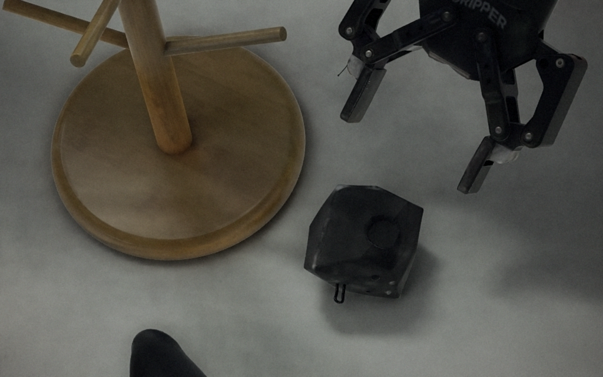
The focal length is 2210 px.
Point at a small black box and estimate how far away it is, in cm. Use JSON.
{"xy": [348, 232], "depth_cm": 134.6}
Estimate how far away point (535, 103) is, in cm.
143.9
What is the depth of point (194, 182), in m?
1.416
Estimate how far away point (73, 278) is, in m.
1.408
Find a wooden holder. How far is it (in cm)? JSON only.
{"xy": [214, 106], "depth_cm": 144.2}
